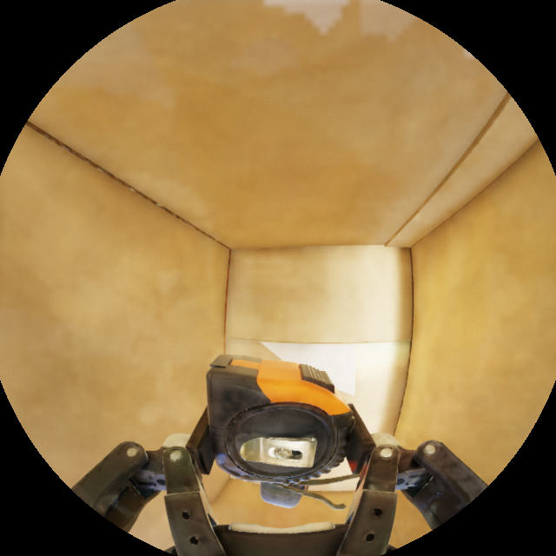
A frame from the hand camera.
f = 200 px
Which is closer to where the photo was taken from, the spot at 360,438 or the spot at 287,497?
a) the spot at 287,497 b) the spot at 360,438
Answer:
b
Please report the distance between the lens and the spot at 345,118.
a) 23.6 centimetres b) 2.5 centimetres c) 5.3 centimetres d) 11.2 centimetres
Answer:
c
Which is nearer to the camera, would you say: the spot at 220,346 or the spot at 325,170?
a) the spot at 325,170 b) the spot at 220,346
Answer:
a
Could you estimate how far the spot at 409,286 is from the camera?
a) 18.3 centimetres b) 9.0 centimetres
Answer:
a
How far apart are the spot at 409,286 and the spot at 376,414 in real space, point to point?
a) 5.6 centimetres b) 14.7 centimetres c) 9.0 centimetres
Answer:
b
